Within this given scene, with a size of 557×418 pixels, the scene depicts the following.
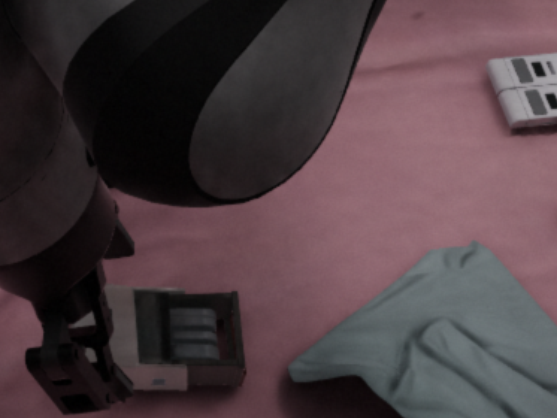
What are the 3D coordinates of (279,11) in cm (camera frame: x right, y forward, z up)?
(0.0, 31.4, 6.1)

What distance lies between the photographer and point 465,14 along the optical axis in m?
0.861

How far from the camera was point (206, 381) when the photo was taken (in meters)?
0.644

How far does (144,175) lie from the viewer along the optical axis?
336 millimetres

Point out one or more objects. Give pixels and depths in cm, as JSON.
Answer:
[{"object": "long flat white slab", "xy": [529, 90], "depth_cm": 80.5}, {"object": "cloth", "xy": [471, 365], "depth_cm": 66.9}]

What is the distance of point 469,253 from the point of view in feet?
2.406

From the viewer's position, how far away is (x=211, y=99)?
0.316m

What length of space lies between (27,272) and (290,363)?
244 mm

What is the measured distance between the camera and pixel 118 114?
1.049ft

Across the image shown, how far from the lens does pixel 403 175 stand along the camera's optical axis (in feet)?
2.507

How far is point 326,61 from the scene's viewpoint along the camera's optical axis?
334 mm

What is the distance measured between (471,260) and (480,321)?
1.98 inches

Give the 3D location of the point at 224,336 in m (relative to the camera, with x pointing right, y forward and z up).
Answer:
(-0.035, 0.672, -0.084)

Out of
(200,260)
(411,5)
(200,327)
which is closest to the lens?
(200,327)

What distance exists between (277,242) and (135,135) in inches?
15.69

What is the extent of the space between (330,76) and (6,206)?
156 millimetres

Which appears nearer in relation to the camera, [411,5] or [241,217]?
[241,217]

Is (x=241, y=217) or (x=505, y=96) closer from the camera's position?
(x=241, y=217)
